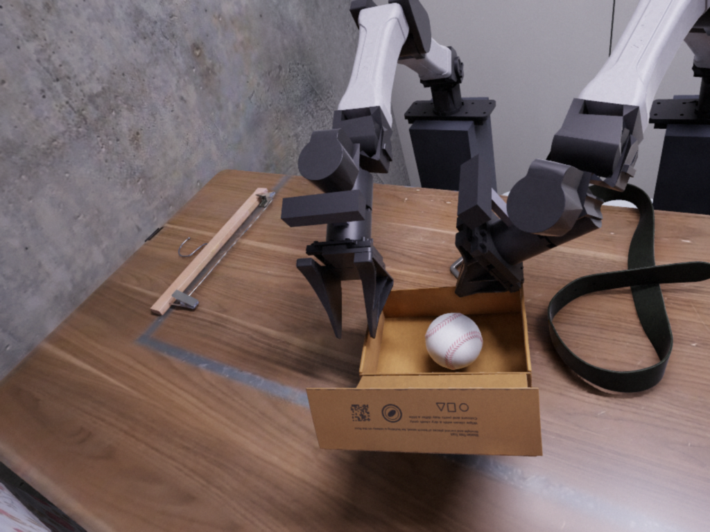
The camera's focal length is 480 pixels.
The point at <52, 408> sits 31 inches from the camera.
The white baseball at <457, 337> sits 23 inches from the camera.
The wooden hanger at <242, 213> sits 40 inches from the camera.
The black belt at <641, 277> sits 25 inches from the camera.
